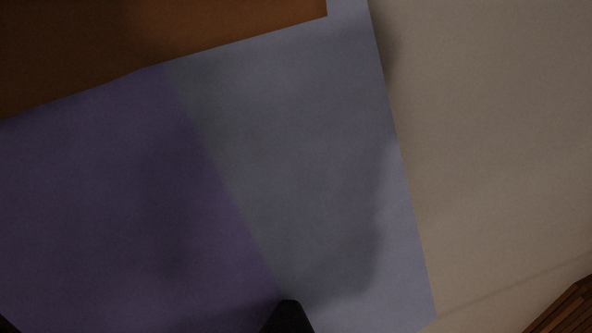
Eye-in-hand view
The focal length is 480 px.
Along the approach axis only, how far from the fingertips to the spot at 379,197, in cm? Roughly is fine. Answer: approx. 1 cm
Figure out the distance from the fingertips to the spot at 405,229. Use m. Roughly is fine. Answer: approx. 0.04 m
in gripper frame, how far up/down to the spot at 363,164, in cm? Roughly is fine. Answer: up: 4 cm
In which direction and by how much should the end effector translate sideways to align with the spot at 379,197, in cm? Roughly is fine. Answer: right: 2 cm
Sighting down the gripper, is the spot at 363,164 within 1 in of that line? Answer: no
